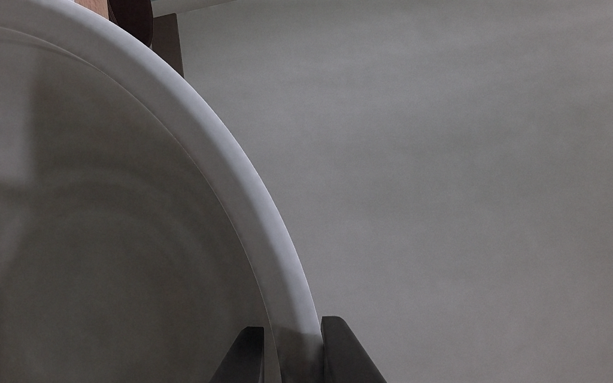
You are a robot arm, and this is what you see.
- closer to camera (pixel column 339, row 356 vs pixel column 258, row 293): pixel column 339, row 356
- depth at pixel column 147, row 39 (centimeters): 160
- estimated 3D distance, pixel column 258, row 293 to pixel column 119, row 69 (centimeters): 6
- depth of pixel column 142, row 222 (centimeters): 16
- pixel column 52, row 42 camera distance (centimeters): 11
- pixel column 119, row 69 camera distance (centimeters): 11
